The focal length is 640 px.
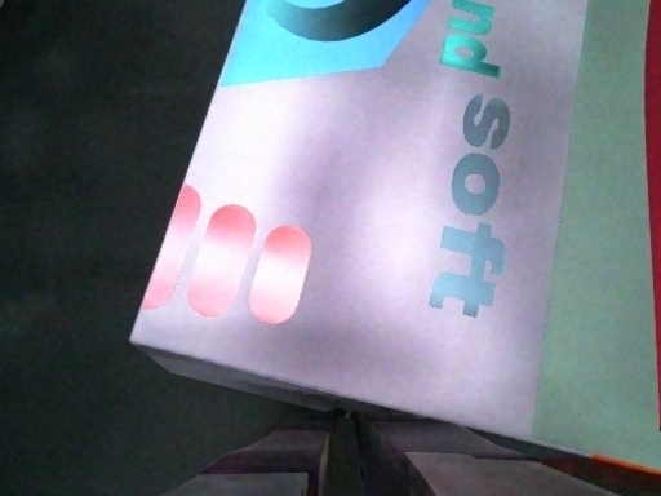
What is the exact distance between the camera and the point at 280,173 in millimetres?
83

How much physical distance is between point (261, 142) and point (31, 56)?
0.117m

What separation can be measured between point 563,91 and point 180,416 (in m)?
0.110

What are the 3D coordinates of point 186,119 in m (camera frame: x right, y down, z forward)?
(-0.038, -0.034, 0.169)

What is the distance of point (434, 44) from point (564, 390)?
50 mm

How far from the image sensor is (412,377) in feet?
0.251

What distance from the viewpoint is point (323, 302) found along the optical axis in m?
0.078

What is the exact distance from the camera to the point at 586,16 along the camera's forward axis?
95mm

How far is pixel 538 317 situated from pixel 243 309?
37 millimetres

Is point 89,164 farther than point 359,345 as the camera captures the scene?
Yes

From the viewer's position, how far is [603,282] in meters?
0.082

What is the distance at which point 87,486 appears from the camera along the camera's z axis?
145 mm

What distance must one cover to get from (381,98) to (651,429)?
0.177ft

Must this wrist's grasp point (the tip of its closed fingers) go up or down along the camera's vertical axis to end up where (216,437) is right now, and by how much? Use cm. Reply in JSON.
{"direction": "down", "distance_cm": 1.9}

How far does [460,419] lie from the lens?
75mm

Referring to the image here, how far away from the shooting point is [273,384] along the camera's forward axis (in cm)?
8.1

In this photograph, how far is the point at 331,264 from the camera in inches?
3.15

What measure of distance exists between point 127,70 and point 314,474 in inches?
5.44

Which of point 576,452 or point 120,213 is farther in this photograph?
point 120,213

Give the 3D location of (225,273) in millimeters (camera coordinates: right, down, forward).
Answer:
(-13, 3, 79)

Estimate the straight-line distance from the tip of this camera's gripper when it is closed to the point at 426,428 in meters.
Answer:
0.022

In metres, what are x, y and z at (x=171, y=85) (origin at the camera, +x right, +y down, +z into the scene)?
(-0.043, -0.043, 0.171)

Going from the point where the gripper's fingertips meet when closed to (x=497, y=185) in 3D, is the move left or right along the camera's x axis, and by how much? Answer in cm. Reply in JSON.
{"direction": "right", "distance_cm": 2.0}

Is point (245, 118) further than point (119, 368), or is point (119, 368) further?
point (119, 368)

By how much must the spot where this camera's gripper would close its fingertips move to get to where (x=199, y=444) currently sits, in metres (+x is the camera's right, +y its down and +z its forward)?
(-0.033, 0.020, 0.057)
